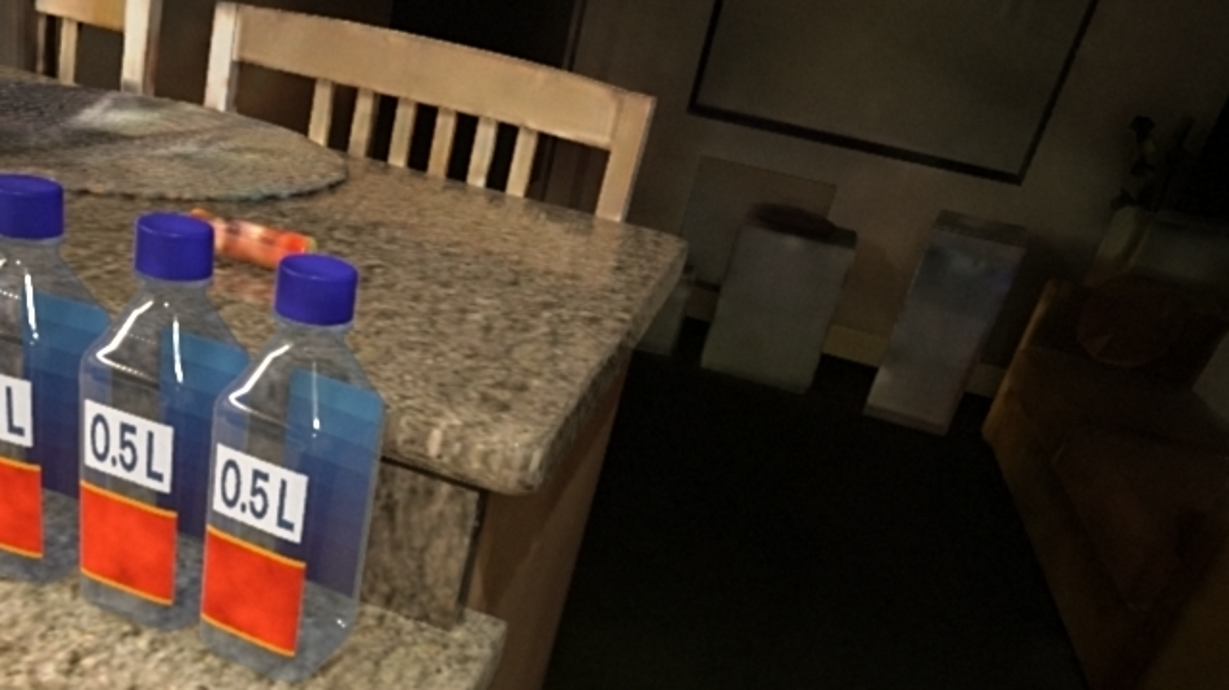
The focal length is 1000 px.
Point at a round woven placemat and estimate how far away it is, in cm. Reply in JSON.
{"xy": [25, 137], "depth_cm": 72.4}
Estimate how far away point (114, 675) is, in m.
0.423
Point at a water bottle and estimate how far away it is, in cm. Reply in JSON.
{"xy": [256, 587], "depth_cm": 41.6}
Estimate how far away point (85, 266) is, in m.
0.517
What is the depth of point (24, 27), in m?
1.096
